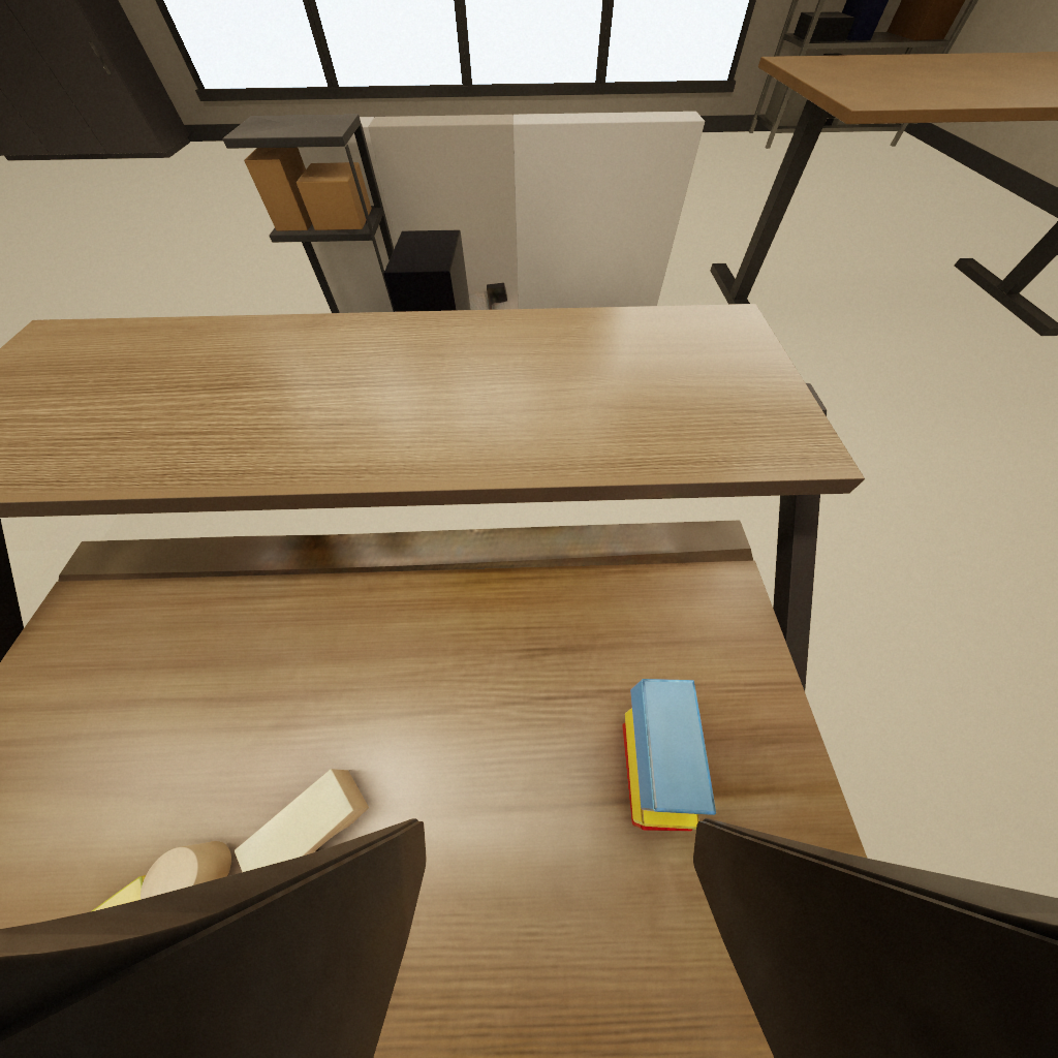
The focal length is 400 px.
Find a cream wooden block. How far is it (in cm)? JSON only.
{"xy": [331, 812], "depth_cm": 24.1}
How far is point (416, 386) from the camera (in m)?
0.293
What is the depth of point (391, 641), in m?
0.326
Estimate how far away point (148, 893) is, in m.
0.220
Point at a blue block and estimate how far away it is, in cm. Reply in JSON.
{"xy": [677, 721], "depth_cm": 21.2}
